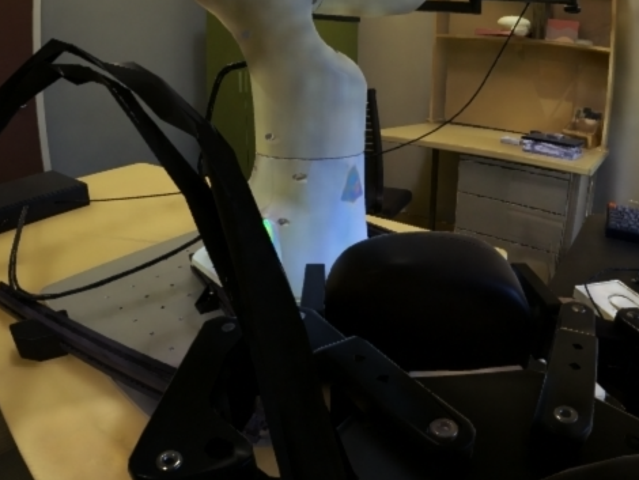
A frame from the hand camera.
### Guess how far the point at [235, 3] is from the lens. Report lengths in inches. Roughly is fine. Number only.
13

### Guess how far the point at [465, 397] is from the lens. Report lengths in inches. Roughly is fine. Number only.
3

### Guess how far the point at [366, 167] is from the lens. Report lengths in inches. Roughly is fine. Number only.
62

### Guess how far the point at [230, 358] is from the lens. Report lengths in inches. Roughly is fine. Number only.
4

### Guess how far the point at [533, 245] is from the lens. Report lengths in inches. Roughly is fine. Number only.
65

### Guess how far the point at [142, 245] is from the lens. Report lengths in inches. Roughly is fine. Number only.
27

